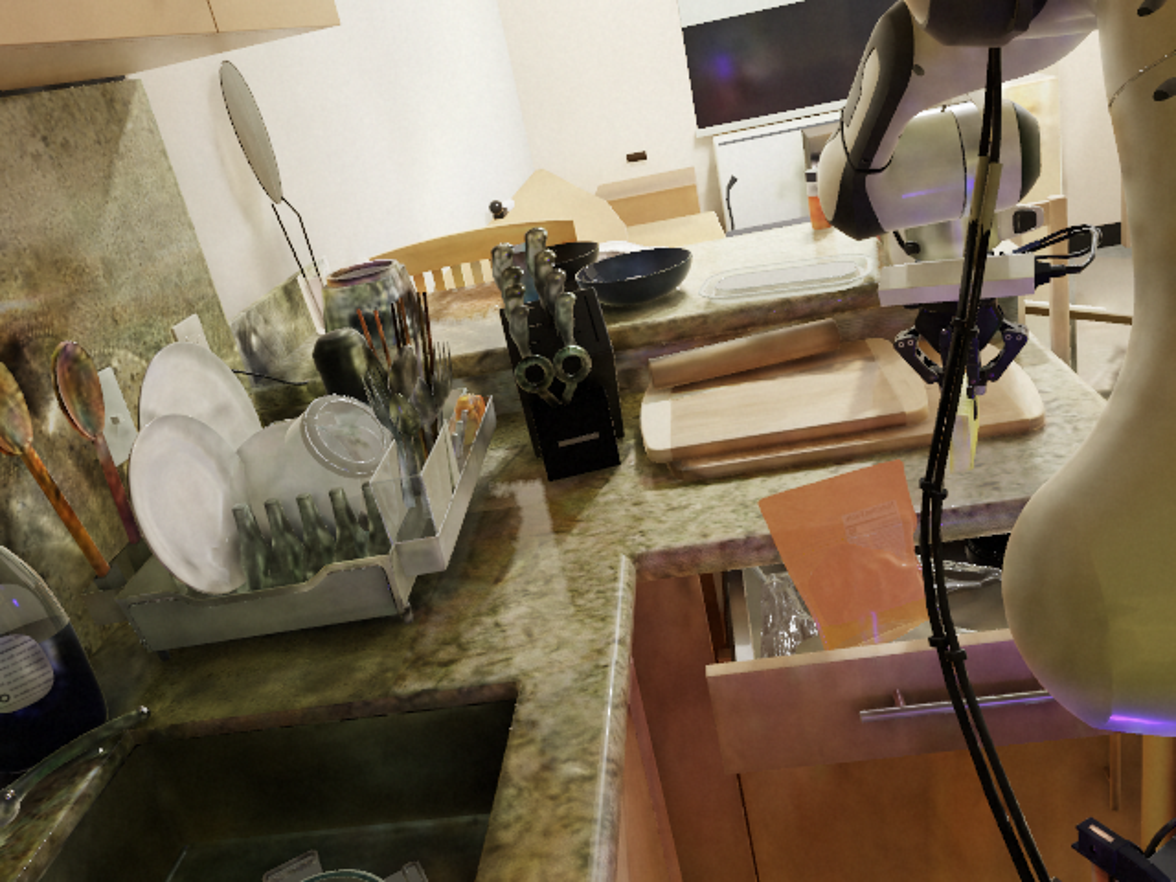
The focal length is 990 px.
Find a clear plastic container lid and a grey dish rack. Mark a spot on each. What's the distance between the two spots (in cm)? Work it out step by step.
Clear plastic container lid: pixel (737, 291), depth ≈ 146.8 cm
Grey dish rack: pixel (313, 570), depth ≈ 107.5 cm
Difference in the image plane ≈ 63.1 cm
Depth difference = 146.8 - 107.5 = 39.3 cm
Straight-line distance = √(difference in the image plane² + depth difference²) = √(63.1² + 39.3²) = 74.3 cm
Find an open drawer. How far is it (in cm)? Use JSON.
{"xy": [813, 682], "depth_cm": 91.4}
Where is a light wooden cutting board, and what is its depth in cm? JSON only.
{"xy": [778, 414], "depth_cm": 125.1}
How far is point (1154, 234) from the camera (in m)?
0.376
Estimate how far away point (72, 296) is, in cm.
117.4
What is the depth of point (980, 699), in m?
0.875
